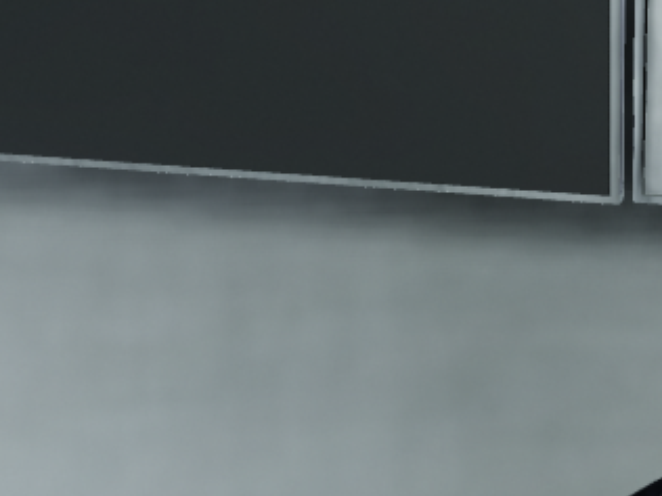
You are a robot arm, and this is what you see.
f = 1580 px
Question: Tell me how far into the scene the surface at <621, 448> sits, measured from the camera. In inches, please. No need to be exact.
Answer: 8 in

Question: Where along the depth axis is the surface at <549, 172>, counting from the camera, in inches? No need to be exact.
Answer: 9 in

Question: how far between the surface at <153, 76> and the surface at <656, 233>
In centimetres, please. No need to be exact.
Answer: 8 cm

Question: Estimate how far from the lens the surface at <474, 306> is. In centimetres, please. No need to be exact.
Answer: 23 cm

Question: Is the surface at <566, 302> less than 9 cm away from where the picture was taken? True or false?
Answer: false

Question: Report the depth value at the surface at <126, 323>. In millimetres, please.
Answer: 240 mm

